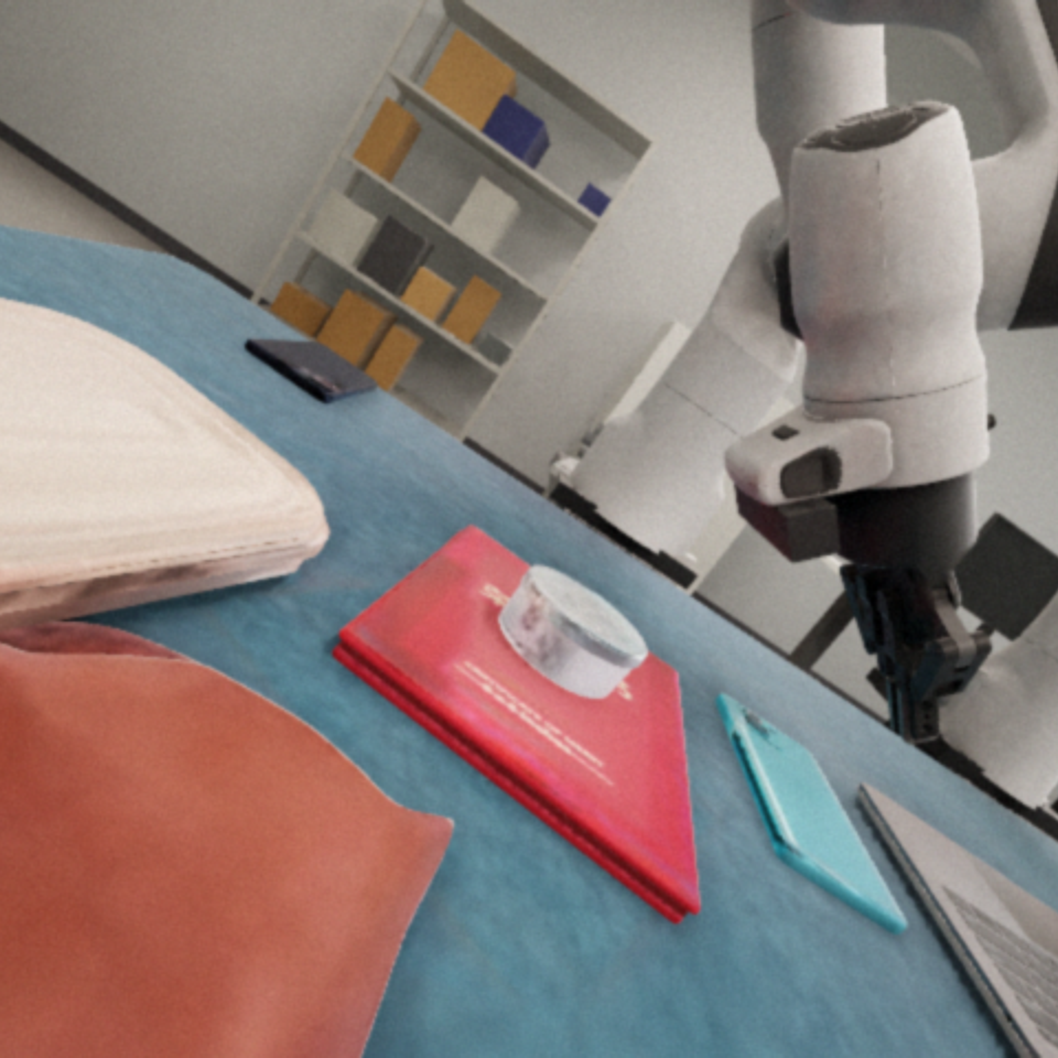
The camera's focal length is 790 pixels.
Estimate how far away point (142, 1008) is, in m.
0.132
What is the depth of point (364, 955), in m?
0.169
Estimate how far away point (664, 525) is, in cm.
78.8
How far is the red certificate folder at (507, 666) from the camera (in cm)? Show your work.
Actual size: about 15.4 cm
Edges: (399, 582), (691, 811)
Size in the image = sqrt((691 - 399)^2 + (811 - 582)^2) = 371 px
Distance = focal length * actual size / size in the image = 790 * 15.4 / 371 = 32.8 cm
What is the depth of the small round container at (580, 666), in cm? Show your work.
Actual size: about 6.2 cm
Edges: (504, 608), (612, 690)
Size in the image = sqrt((612 - 504)^2 + (690 - 608)^2) = 136 px
Distance = focal length * actual size / size in the image = 790 * 6.2 / 136 = 36.0 cm
